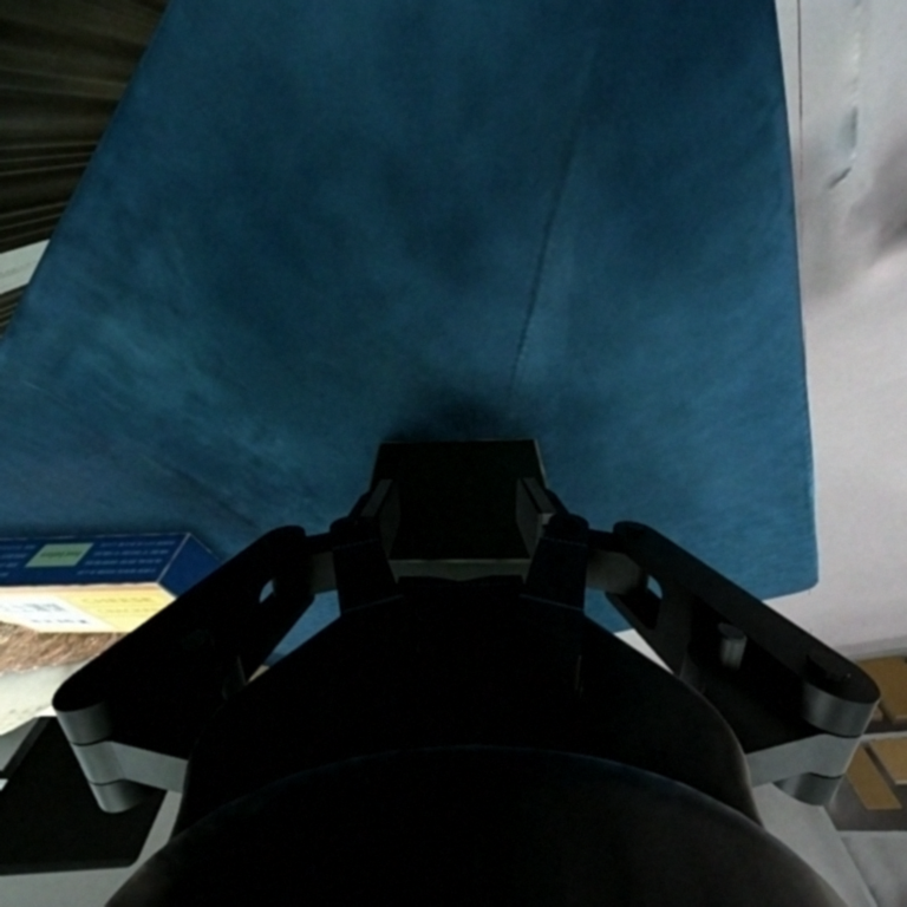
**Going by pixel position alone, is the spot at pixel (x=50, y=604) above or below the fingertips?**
below

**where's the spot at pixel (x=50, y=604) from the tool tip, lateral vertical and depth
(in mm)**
342 millimetres left, 142 millimetres down, 101 millimetres forward

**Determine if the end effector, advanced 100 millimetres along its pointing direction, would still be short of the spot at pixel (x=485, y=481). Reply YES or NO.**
NO

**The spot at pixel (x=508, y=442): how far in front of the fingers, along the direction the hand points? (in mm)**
75 millimetres

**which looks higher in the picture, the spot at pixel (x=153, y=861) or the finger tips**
the finger tips

